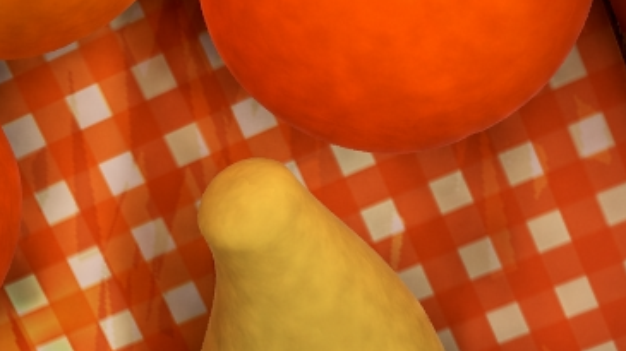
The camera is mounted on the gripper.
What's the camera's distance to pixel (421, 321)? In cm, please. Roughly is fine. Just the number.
13

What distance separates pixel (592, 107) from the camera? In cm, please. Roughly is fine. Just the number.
15

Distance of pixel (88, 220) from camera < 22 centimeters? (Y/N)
Y

